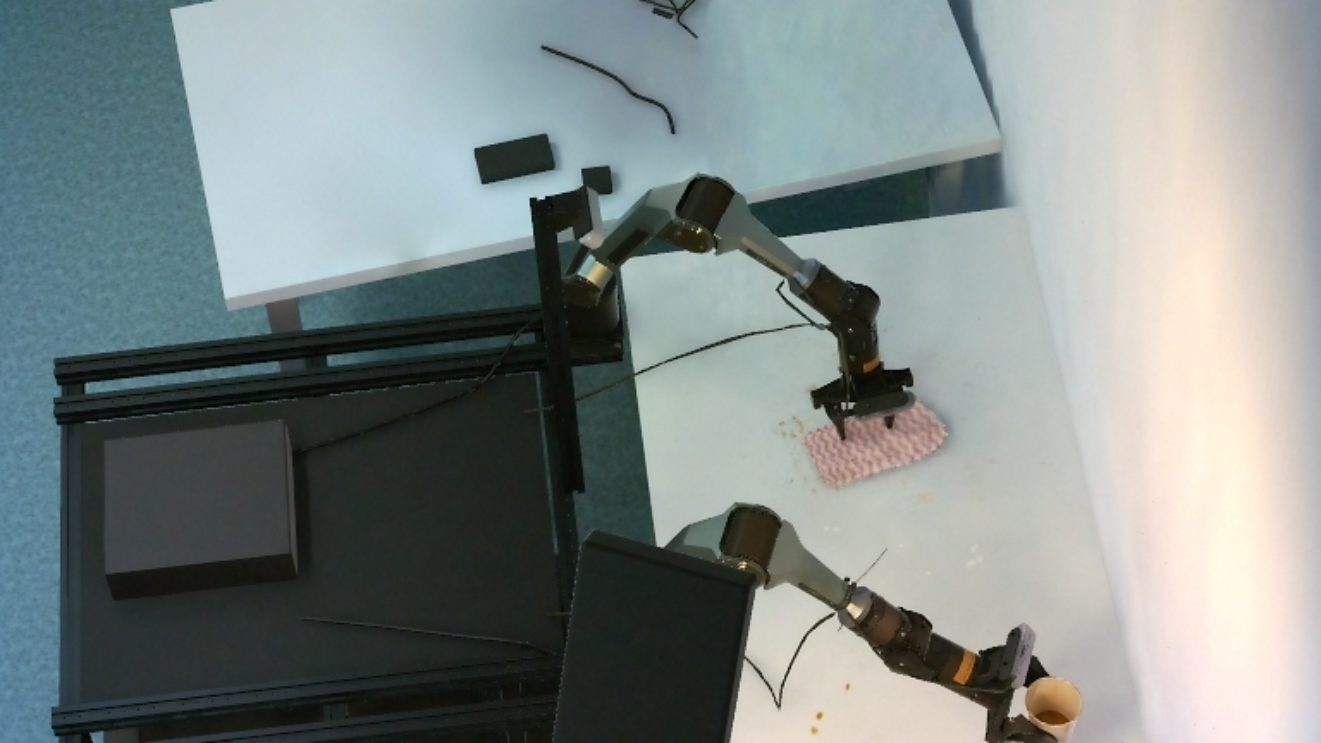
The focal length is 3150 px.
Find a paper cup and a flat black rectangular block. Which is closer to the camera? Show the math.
Paper cup: at (1063, 709), depth: about 409.6 cm
Flat black rectangular block: at (491, 164), depth: about 479.3 cm
Compare the depths: 409.6 < 479.3
Closer: paper cup
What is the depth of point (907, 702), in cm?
422.0
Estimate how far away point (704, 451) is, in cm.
447.9
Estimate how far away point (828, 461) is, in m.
4.449
